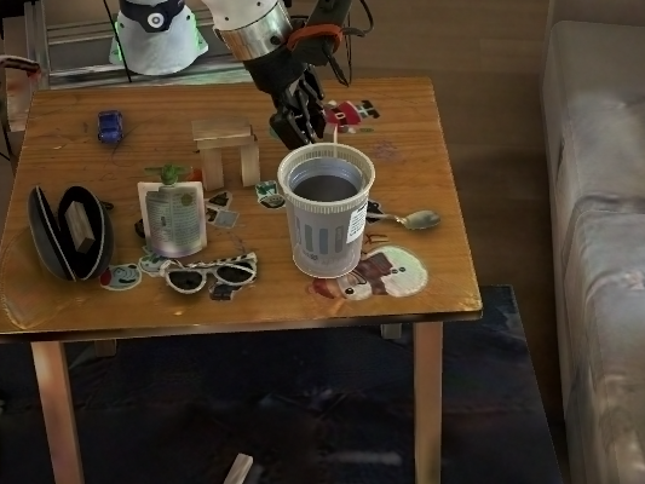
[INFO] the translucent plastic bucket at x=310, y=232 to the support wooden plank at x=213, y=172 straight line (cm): 23
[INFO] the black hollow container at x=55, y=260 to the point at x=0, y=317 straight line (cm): 10
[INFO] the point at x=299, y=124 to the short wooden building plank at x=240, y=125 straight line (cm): 8
